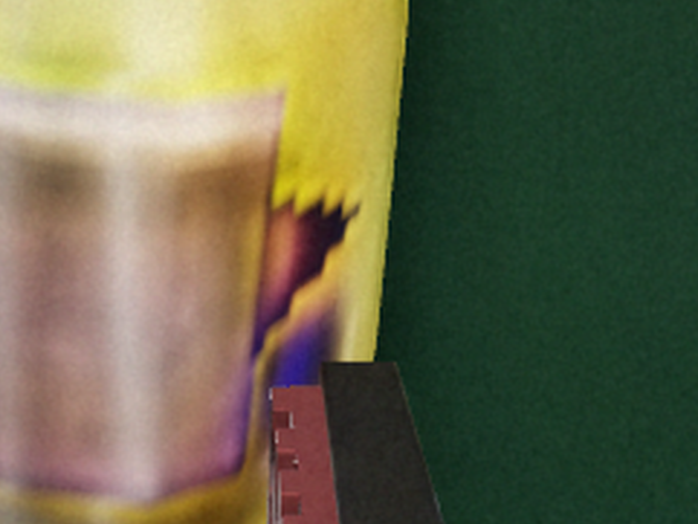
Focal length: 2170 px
estimated depth of the surface at [111, 99] (centimetres): 12.6
estimated depth of the surface at [178, 288] (centimetres): 12.8
estimated depth of the surface at [247, 348] (centimetres): 13.4
